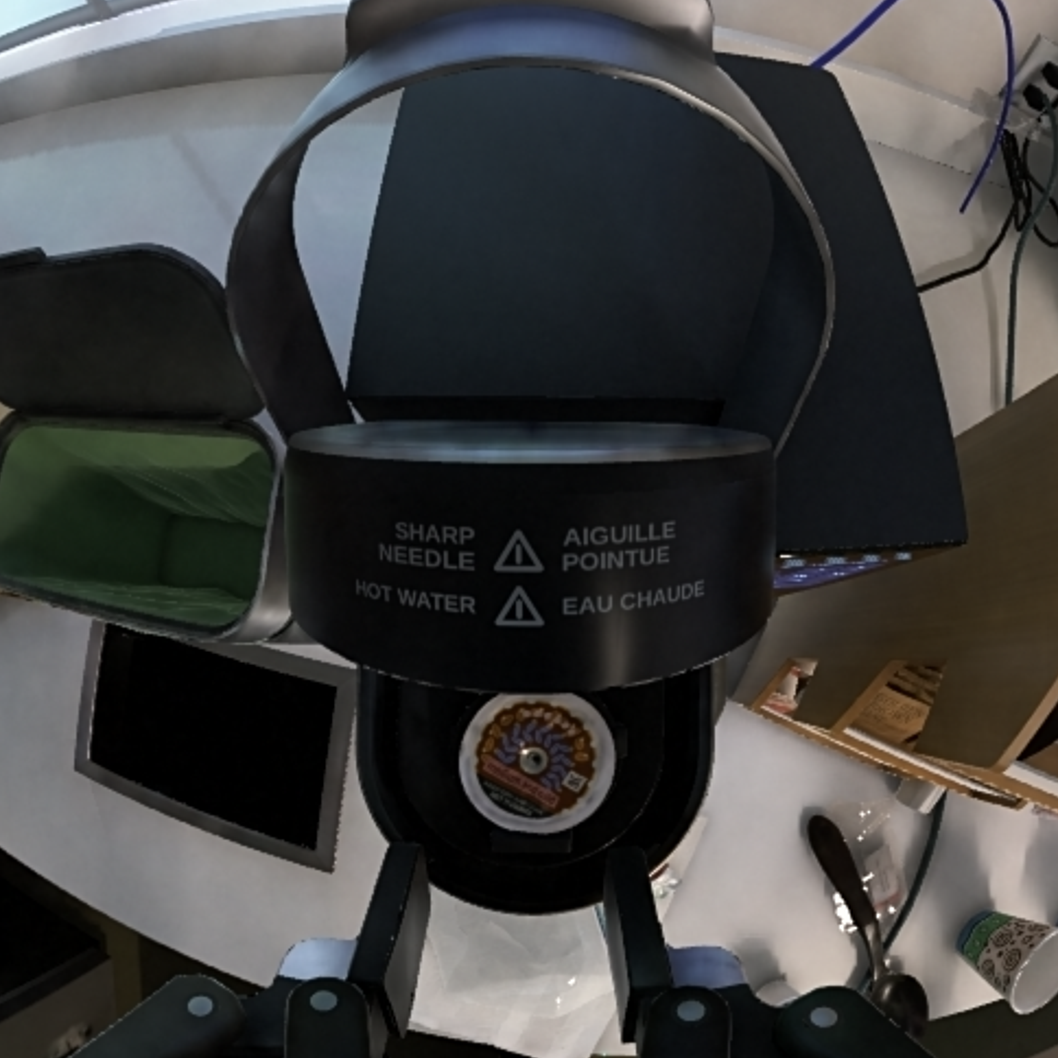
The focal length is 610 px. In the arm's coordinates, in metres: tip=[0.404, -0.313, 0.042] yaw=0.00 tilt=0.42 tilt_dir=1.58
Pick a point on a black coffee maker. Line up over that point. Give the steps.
Black coffee maker: at (707, 337)
Where the gripper would land: (524, 792)
Gap right in the picture ≈ 0.058 m
Gap up in the picture ≈ 0.140 m
Picture right, in the arm's axes = (cos(yaw), sin(yaw)) = (cos(0.00), sin(0.00)) = (1.000, 0.000)
Picture up, in the arm's axes = (-sin(yaw), cos(yaw)) = (0.000, 1.000)
Move = gap right × picture right + gap up × picture up = 0.058 × (1.000, 0.000) + 0.140 × (0.000, 1.000) = (0.058, 0.140) m
New position = tip + move = (0.404, -0.313) + (0.058, 0.140) = (0.462, -0.173) m
Distance to move = √(0.058² + 0.140²) = 0.152 m
Lined up to begin with (within 0.02 m)? 0.152 ≥ 0.02, so no
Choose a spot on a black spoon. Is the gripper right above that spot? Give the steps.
Black spoon: at (825, 836)
Where the gripper would land: (524, 792)
Gap right in the picture ≈ 0.239 m
Gap up in the picture ≈ -0.135 m
Picture right, in the arm's axes = (cos(yaw), sin(yaw)) = (cos(0.00), sin(0.00)) = (1.000, 0.000)
Picture up, in the arm's axes = (-sin(yaw), cos(yaw)) = (0.000, 1.000)
Move = gap right × picture right + gap up × picture up = 0.239 × (1.000, 0.000) + (-0.135) × (0.000, 1.000) = (0.239, -0.135) m
New position = tip + move = (0.404, -0.313) + (0.239, -0.135) = (0.643, -0.448) m
Distance to move = √(0.239² + (-0.135)²) = 0.274 m
Lined up (within 0.02 m)? 0.274 ≥ 0.02, so no
